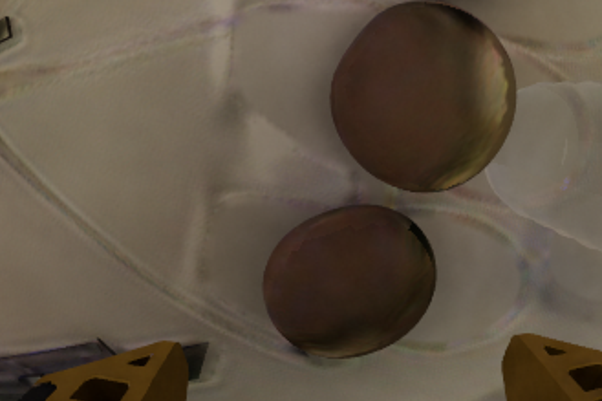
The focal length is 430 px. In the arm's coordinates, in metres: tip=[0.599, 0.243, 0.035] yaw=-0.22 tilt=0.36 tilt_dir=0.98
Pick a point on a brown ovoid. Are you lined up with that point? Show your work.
Brown ovoid: at (361, 282)
Going straight down, the gripper lands at: (334, 313)
Gap right in the image: about 0.008 m
Gap up in the image: about 0.010 m
Image right, in the arm's axes = (cos(yaw), sin(yaw)) = (cos(-0.22), sin(-0.22)) = (0.976, -0.218)
Image up, in the arm's axes = (-sin(yaw), cos(yaw)) = (0.218, 0.976)
Move = gap right * image right + gap up * image up = 0.008 * (0.976, -0.218) + 0.010 * (0.218, 0.976) = (0.010, 0.008) m
New position = tip + move = (0.599, 0.243) + (0.010, 0.008) = (0.609, 0.251) m
Length of the move = sqrt(0.010^2 + 0.008^2) = 0.013 m
Lined up (within 0.02 m)? 0.013 < 0.02, so yes
